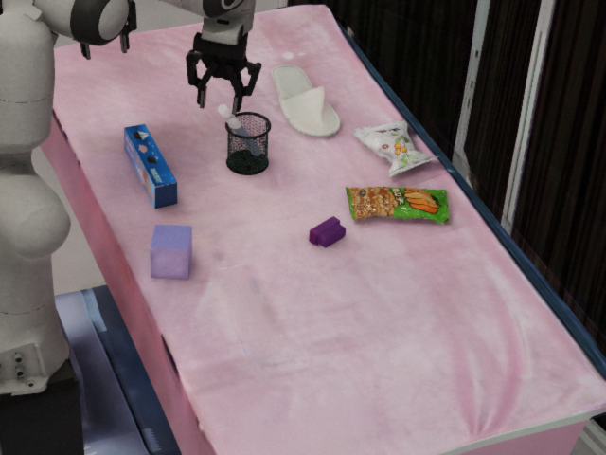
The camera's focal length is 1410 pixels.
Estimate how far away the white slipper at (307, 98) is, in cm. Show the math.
Physical size ~ 9.8 cm
Opposite edges: (283, 111), (323, 90)
Size in pixels = sqrt((323 - 283)**2 + (111 - 90)**2) = 45 px
Depth = focal length * physical size / size in pixels = 1410 * 9.8 / 45 = 307.1 cm
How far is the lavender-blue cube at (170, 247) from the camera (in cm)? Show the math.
Physical size ~ 9.9 cm
Opposite edges: (170, 224), (170, 279)
Size in pixels = 279 - 224 = 55 px
Depth = focal length * physical size / size in pixels = 1410 * 9.9 / 55 = 253.8 cm
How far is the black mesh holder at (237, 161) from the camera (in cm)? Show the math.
Physical size ~ 12.7 cm
Opposite edges: (248, 111), (248, 175)
Size in pixels = 175 - 111 = 64 px
Depth = focal length * physical size / size in pixels = 1410 * 12.7 / 64 = 279.8 cm
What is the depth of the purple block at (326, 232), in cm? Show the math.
Physical size ~ 6.4 cm
Opposite edges: (311, 242), (340, 225)
Size in pixels = sqrt((340 - 311)**2 + (242 - 225)**2) = 34 px
Depth = focal length * physical size / size in pixels = 1410 * 6.4 / 34 = 265.4 cm
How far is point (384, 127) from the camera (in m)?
2.926
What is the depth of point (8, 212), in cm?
206.8
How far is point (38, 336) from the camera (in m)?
2.268
